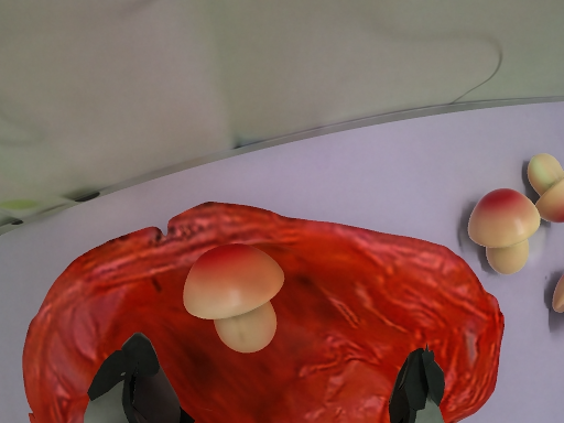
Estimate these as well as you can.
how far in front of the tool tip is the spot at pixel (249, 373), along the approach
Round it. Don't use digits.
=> Four centimetres
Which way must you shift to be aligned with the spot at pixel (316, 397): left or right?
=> Right
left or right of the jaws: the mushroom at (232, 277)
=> Left
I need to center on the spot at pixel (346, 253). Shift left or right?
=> Right
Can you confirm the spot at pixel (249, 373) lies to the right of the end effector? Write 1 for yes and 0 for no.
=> 0
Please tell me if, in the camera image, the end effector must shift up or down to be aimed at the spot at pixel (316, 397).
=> Down
